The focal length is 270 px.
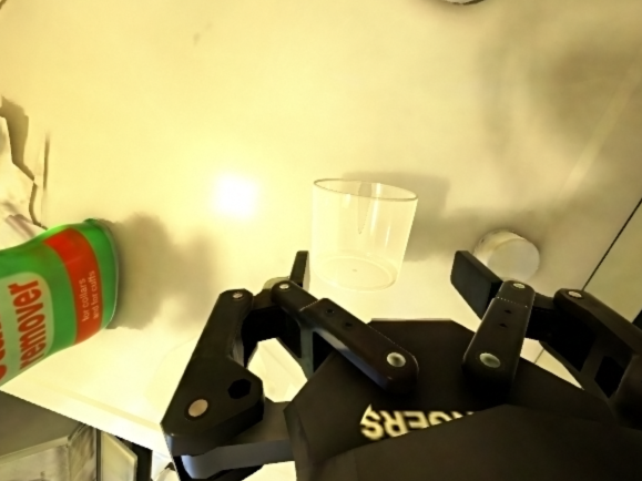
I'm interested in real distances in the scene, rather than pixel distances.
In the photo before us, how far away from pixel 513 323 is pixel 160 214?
0.856 feet

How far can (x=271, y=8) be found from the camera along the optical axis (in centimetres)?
18.3

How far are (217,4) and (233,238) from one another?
169 millimetres

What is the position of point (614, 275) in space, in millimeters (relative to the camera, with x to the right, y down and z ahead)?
(212, 25, 187)

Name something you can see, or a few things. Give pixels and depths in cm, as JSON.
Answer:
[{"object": "clear measuring cap", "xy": [362, 244], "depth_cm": 15.1}]

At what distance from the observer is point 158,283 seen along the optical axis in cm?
26.2

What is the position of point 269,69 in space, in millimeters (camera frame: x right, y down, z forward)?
(-36, -123, 193)

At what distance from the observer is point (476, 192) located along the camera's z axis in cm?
19.1

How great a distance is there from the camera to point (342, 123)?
0.19 meters

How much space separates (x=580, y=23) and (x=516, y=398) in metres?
0.22

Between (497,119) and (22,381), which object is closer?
(497,119)

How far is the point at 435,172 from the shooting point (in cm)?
19.2

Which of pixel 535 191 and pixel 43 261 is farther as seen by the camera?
pixel 43 261

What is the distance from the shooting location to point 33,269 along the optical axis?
0.20 m

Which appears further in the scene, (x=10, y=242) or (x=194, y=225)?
(x=10, y=242)

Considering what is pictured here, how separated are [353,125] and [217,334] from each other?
16.4cm

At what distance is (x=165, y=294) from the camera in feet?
0.87

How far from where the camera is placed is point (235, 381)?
7.2 centimetres
